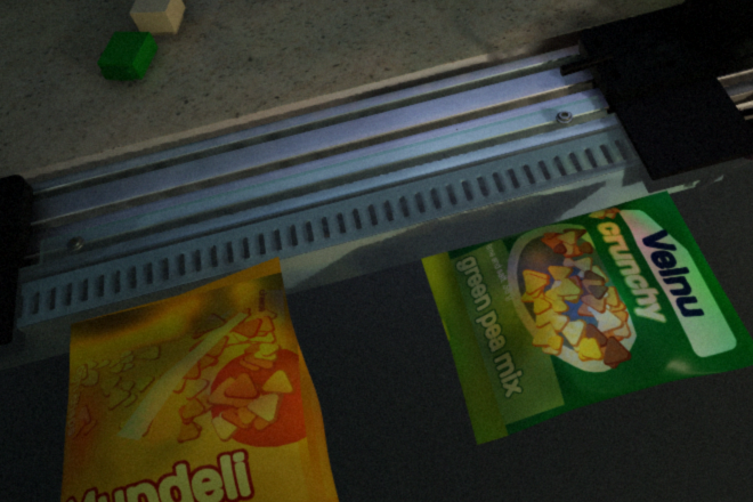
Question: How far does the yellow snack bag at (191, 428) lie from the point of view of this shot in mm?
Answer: 331 mm

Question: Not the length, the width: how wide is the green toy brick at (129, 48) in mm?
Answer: 36 mm

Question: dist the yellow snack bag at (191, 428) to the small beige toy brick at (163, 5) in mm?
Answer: 384 mm

